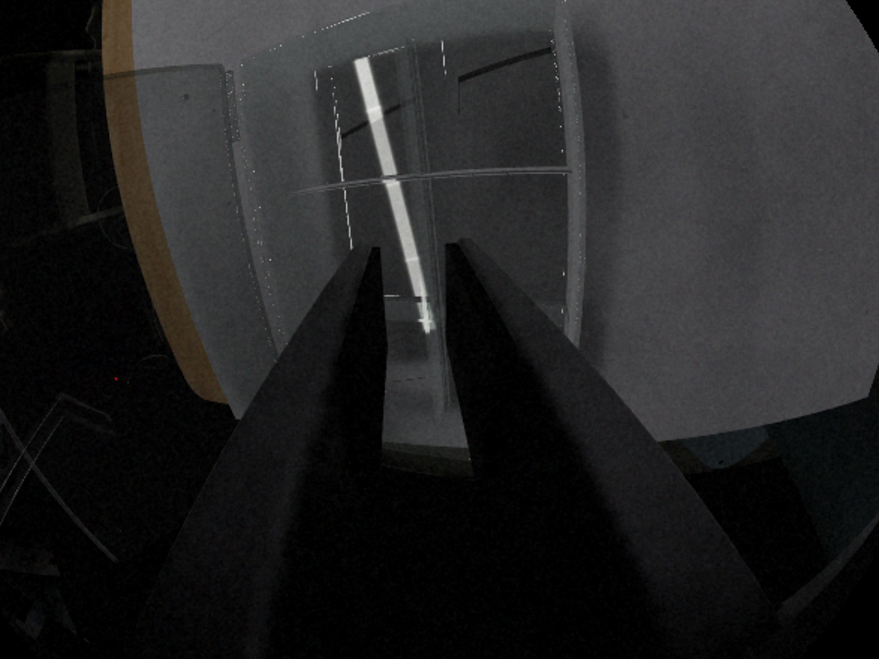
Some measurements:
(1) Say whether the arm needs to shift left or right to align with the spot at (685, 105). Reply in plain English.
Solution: To bring the tool in line with the spot at (685, 105), nudge it right.
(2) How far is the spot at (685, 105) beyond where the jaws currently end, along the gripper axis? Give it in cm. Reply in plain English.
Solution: Depth-wise, along the approach, the spot at (685, 105) lies in front of the fingers by 3.5 centimeters.
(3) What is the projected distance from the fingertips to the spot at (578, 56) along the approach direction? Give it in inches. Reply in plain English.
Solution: The remaining forward travel before the fingers are even with the spot at (578, 56) is 2.0 inches.
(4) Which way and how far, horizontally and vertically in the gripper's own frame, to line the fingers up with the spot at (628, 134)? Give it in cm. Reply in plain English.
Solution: In the gripper frame, pointing the fingers straight at the spot at (628, 134) calls for a shift of 8.7 centimeters to the right and 5.1 centimeters up.
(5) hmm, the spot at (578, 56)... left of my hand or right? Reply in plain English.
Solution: With the gripper as reference, the spot at (578, 56) sits to the right.
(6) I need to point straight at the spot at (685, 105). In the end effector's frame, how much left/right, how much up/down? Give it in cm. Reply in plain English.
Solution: In the tool frame, pointing the fingers straight at the spot at (685, 105) calls for a shift of 11.1 centimeters to the right and 6.8 centimeters up.
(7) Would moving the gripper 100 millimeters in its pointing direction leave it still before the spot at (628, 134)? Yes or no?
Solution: no
